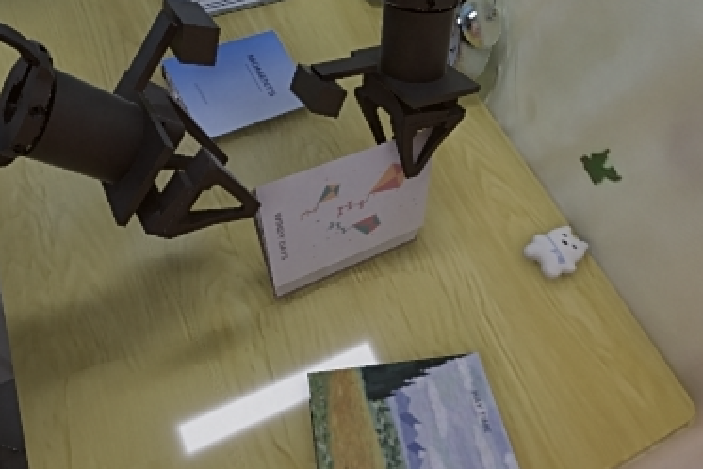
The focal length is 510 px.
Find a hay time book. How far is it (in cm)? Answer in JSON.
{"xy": [436, 407], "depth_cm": 47.5}
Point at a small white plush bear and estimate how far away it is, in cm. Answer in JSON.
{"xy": [564, 249], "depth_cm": 59.0}
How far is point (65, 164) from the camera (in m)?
0.315
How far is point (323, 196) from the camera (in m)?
0.451
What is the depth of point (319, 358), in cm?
50.8
